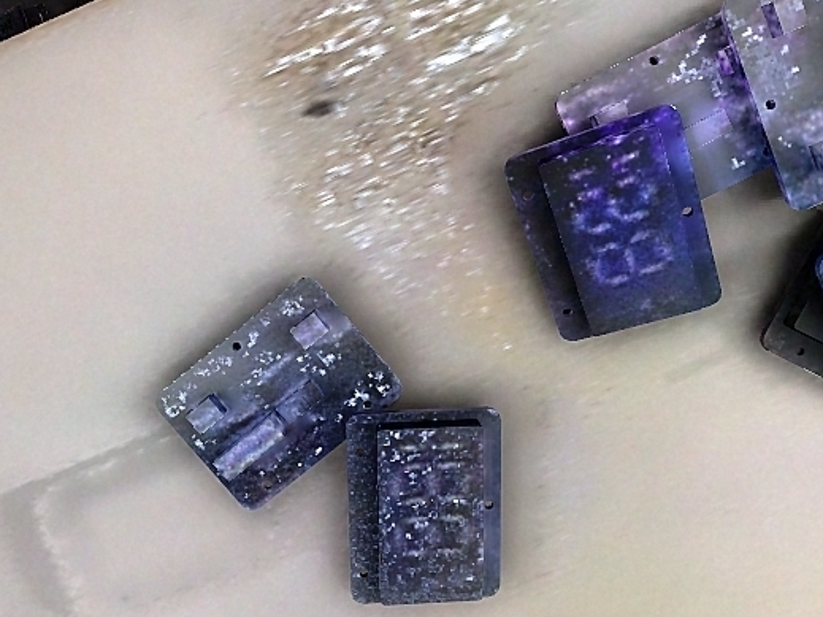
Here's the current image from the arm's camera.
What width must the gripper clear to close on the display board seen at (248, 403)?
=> 44 mm
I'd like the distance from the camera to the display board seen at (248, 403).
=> 134 mm
